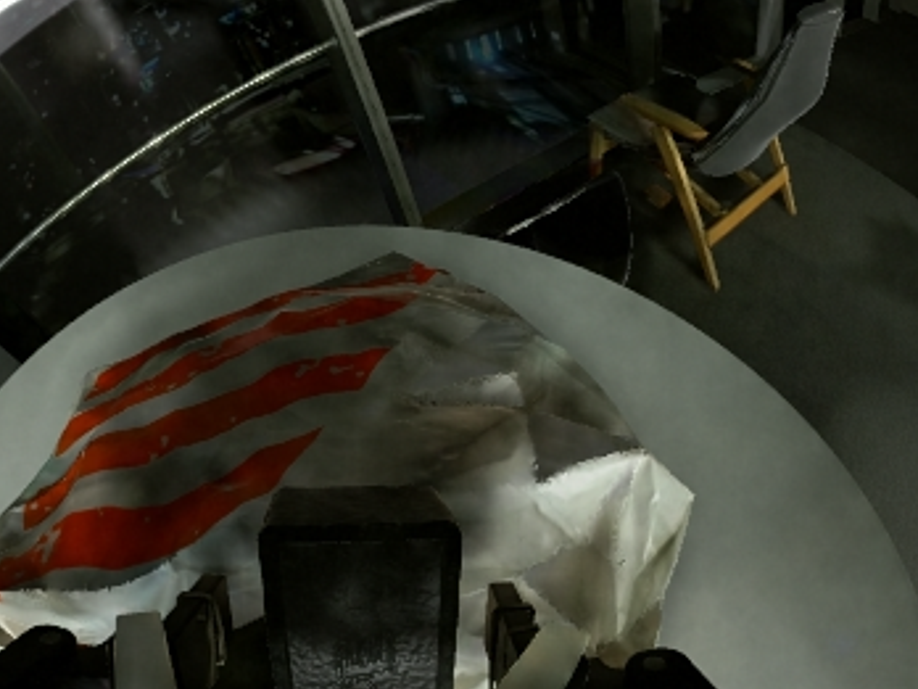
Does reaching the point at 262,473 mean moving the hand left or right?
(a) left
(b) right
(a)
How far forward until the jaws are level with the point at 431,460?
0.015 m.
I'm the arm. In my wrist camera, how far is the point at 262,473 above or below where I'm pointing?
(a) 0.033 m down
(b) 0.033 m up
(b)
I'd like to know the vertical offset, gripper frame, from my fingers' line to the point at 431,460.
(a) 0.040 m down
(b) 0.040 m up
(b)
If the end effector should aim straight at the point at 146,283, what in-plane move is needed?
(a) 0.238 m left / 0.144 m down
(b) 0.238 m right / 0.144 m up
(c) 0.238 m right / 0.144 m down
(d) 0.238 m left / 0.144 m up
(d)
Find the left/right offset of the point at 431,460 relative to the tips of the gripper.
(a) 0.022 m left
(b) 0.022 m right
(b)
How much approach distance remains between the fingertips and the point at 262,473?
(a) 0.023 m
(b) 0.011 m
(a)
